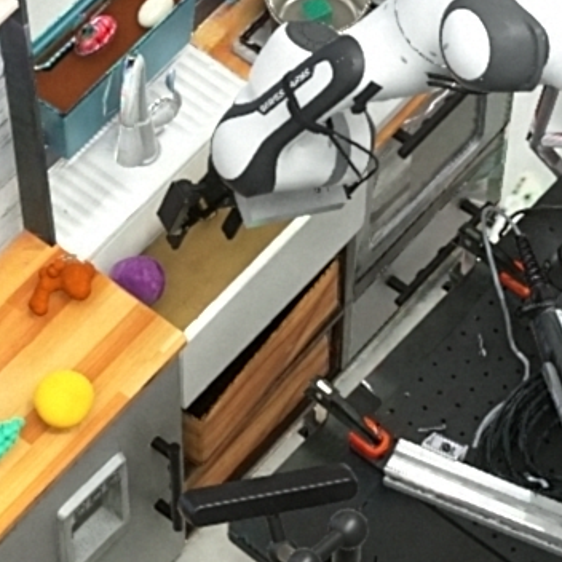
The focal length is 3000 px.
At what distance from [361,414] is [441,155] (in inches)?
28.56

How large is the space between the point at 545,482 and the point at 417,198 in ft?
2.77

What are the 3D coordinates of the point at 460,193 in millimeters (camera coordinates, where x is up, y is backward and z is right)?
(116, -4004, 239)

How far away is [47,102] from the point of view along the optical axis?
3420 mm

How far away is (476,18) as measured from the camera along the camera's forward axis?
2857 mm

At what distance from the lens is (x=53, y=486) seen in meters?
3.39

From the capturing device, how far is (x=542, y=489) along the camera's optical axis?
10.445 feet

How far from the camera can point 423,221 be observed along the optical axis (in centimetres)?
393.9

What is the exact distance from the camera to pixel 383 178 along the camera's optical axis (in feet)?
12.35

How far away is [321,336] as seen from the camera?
3.87 metres

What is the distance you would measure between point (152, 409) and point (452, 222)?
2.312ft

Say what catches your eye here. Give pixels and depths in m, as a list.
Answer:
- teal bumpy toy [2, 438]: 3.337 m
- lumpy orange toy [55, 277]: 3.445 m
- rounded yellow toy [53, 391]: 3.348 m

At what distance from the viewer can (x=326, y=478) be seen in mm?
2865

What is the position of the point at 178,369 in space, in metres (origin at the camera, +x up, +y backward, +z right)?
(-0.103, -3.487, -0.120)

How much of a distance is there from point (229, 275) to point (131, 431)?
24.4cm

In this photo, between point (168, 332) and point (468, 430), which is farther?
point (168, 332)

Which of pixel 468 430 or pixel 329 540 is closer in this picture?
pixel 329 540

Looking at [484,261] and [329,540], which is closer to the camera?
[329,540]
